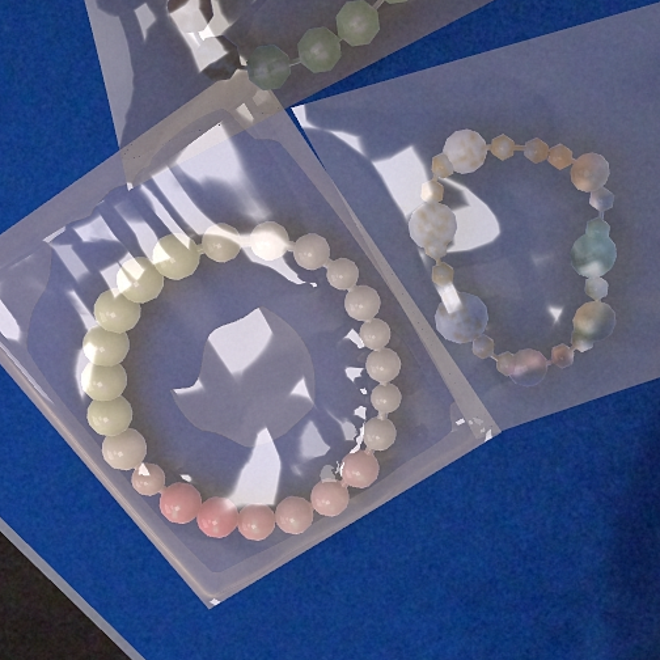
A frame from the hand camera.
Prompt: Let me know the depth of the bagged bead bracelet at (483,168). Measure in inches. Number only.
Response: 7.9

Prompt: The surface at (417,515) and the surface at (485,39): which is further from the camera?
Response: surface at (417,515)

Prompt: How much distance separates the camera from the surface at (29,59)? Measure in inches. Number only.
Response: 7.9

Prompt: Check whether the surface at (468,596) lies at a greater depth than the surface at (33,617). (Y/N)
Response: N

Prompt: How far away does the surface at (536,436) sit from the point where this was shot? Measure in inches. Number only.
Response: 8.8

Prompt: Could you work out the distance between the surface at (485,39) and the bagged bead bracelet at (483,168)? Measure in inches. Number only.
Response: 0.9

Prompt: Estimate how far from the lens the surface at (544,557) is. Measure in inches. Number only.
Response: 9.2

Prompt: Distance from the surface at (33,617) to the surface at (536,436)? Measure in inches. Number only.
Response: 11.6

